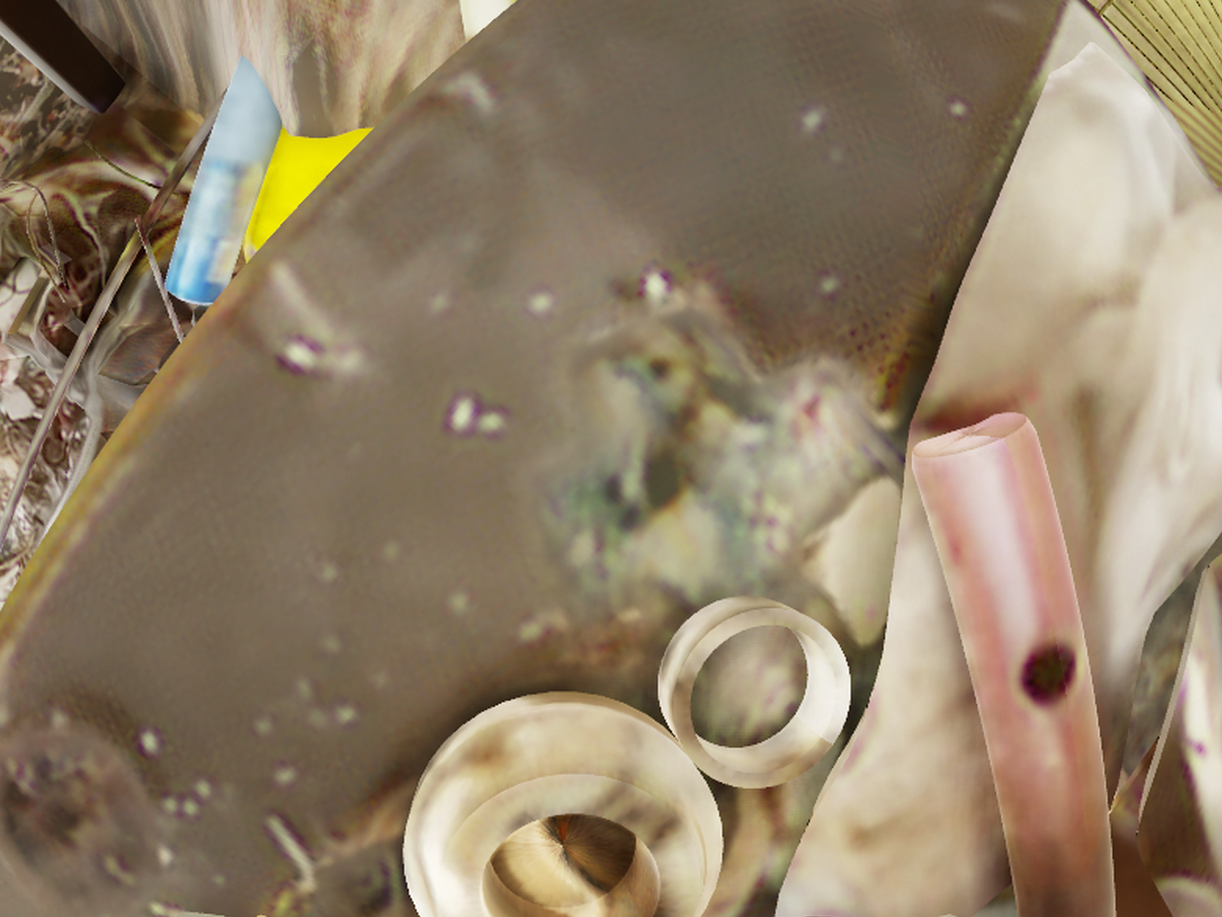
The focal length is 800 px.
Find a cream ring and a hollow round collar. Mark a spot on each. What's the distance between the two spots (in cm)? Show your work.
Cream ring: at (824, 690), depth ≈ 12.3 cm
Hollow round collar: at (533, 870), depth ≈ 12.3 cm
Offset in the image plane ≈ 5.5 cm
Depth offset = 12.3 - 12.3 = 0.0 cm
Distance = √(offset in the image plane² + depth offset²) = √(5.5² + 0.0²) = 5.5 cm
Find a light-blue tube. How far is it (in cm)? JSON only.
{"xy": [220, 223], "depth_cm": 40.0}
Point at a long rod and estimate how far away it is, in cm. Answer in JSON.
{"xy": [10, 513], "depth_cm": 45.9}
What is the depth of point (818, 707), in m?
0.125
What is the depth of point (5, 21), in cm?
29.6
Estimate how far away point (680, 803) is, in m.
0.111
